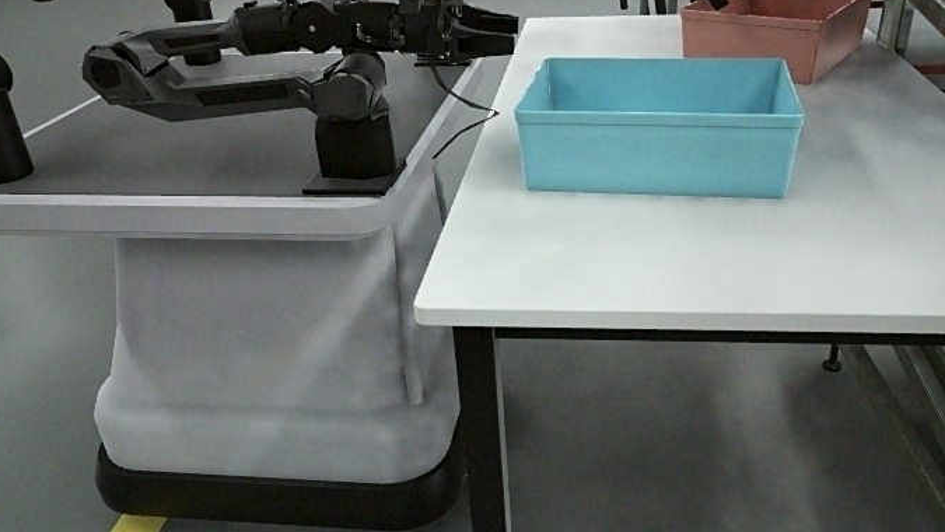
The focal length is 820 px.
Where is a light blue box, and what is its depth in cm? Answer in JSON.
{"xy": [679, 140], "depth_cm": 91.9}
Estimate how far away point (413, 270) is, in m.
1.38
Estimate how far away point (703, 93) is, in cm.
111.3
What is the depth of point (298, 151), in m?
1.16
